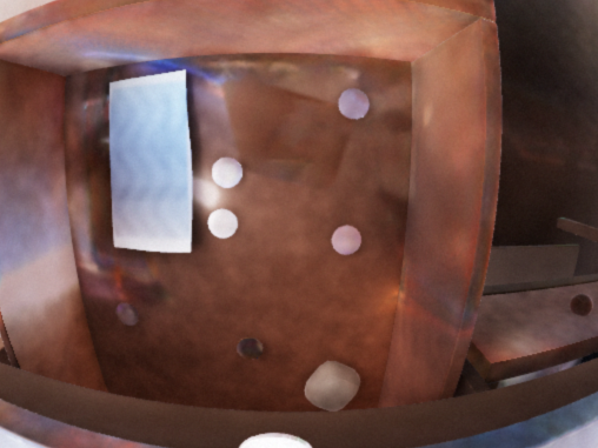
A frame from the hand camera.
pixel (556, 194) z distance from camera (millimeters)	823
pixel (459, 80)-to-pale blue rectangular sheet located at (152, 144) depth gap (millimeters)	69
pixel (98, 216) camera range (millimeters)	259
